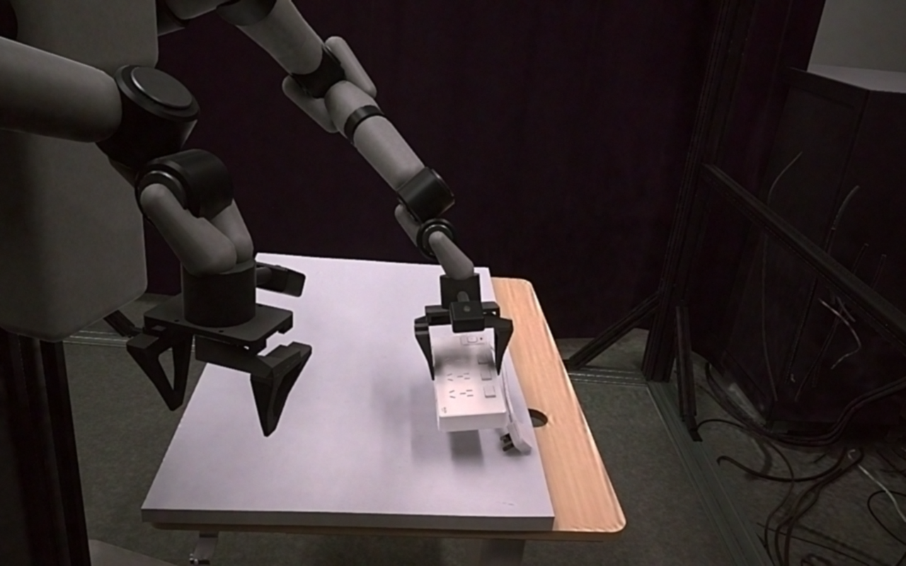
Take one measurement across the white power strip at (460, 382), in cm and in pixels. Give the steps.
Physical size ≈ 8.9 cm
Edge pixels: (434, 385), (498, 380)
Size in pixels = √((498 − 434)² + (385 − 380)²) = 64 px
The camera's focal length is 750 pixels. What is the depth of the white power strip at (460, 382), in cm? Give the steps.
Depth = focal length × physical size / size in pixels = 750 × 8.9 / 64 = 104.3 cm
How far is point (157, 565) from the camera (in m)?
1.36
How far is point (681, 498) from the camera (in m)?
2.00
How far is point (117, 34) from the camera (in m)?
0.78
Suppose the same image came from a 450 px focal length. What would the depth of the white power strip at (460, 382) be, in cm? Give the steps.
Depth = focal length × physical size / size in pixels = 450 × 8.9 / 64 = 62.6 cm
